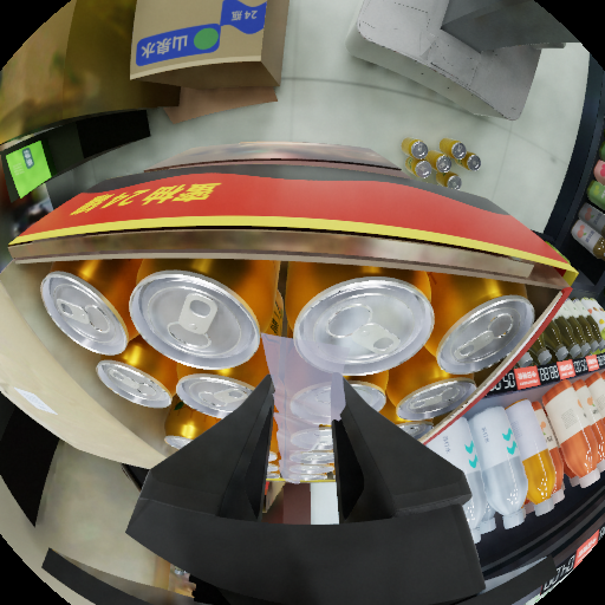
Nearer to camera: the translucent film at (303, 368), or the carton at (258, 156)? translucent film
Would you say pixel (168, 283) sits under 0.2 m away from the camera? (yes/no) yes
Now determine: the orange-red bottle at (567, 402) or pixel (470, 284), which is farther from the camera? orange-red bottle at (567, 402)
